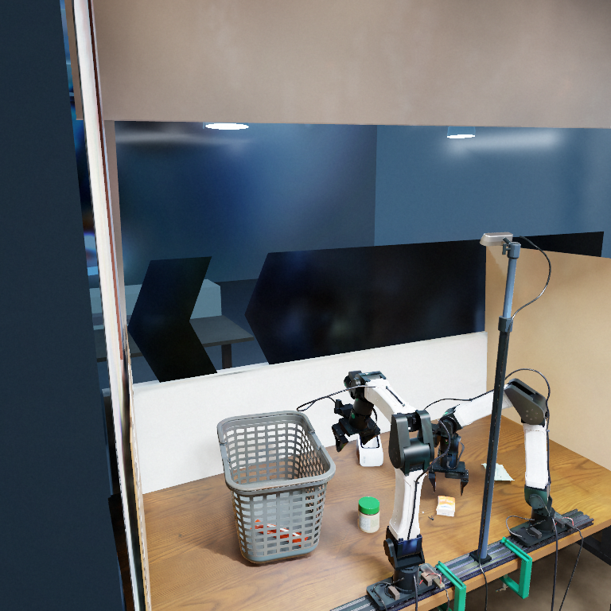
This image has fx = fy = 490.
Could you estimate how far the gray plastic basket at (x=292, y=510) is from the camera? Roughly is fine. The camera is 1.3 metres from the gray plastic basket at (x=292, y=510).
Could you estimate how far the green-lidded container at (x=371, y=526) is from the camera? Roughly is fine. The camera is 1.5 metres from the green-lidded container at (x=371, y=526).
Could you estimate how far the point at (x=227, y=579) is from the camera? Roughly is fine. The camera is 1.3 metres from the point at (x=227, y=579).
Could you estimate how far the point at (x=397, y=546) is from the camera? Roughly is fine. The camera is 1.2 metres from the point at (x=397, y=546).
Could you estimate how far the point at (x=520, y=509) is from the camera? Roughly is fine. The camera is 1.6 metres from the point at (x=520, y=509).
Could you estimate how far the point at (x=335, y=48) is from the camera? Roughly is fine. The camera is 1.7 metres from the point at (x=335, y=48).
